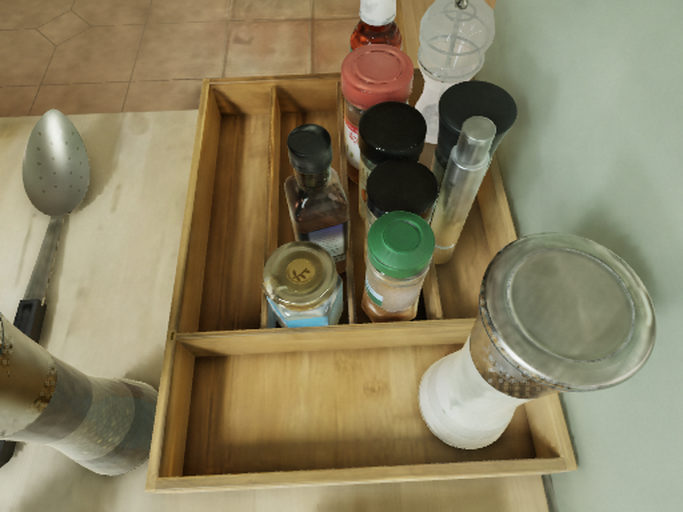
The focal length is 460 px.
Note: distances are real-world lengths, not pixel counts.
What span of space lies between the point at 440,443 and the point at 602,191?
0.199 m

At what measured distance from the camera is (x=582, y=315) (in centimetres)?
17.1

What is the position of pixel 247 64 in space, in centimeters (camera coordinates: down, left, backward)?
(-79.1, 38.9, -189.2)

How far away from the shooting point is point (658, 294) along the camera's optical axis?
20.6cm

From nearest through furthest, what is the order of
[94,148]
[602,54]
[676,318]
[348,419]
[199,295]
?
[676,318]
[602,54]
[348,419]
[199,295]
[94,148]

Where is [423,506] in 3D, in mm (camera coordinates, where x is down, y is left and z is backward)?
(173, -57, -316)

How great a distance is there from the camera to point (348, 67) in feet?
1.128

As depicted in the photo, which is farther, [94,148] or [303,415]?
[94,148]

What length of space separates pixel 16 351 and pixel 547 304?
0.731 ft

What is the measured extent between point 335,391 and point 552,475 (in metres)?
0.163

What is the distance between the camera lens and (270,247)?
0.365 metres

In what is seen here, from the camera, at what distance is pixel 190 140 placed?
480 mm

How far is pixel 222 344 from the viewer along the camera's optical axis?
33.7 centimetres

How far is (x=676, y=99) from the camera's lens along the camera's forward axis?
0.190 m

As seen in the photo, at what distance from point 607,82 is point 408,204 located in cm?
12.6

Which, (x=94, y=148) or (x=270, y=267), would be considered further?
(x=94, y=148)

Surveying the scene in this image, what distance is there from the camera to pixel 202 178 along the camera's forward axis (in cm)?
40.4
